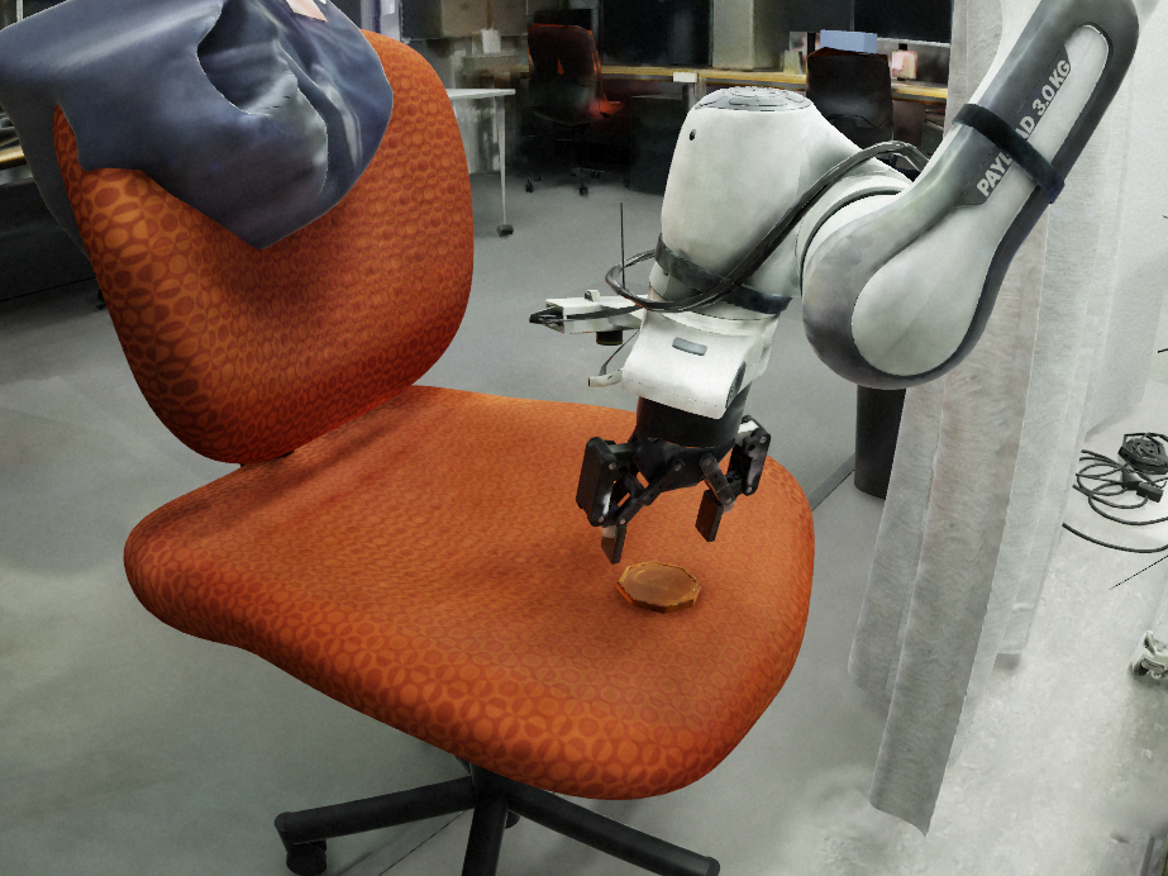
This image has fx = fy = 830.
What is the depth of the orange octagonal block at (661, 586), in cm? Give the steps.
Real span ≈ 6.4 cm
Edges: (620, 576), (697, 596)
Span in the image = √((697 − 620)² + (596 − 576)²) = 80 px
Depth = focal length × real span ÷ span in the image = 830 × 6.4 ÷ 80 = 66.4 cm
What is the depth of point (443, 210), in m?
0.877
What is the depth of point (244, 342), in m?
0.621
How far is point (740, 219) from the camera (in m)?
0.467
